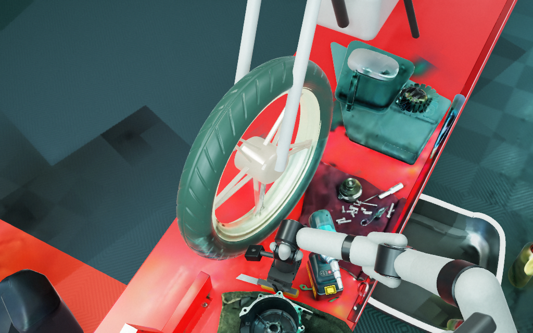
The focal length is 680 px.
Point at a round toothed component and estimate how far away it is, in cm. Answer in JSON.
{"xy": [417, 97], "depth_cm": 219.0}
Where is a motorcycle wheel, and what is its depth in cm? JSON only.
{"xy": [236, 112], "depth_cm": 151.7}
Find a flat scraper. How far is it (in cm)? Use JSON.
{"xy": [256, 282], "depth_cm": 187.8}
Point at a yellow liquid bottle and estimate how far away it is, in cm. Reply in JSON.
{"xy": [518, 271], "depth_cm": 249.2}
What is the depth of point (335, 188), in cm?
205.1
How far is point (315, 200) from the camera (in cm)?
201.6
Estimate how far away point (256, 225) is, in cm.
188.6
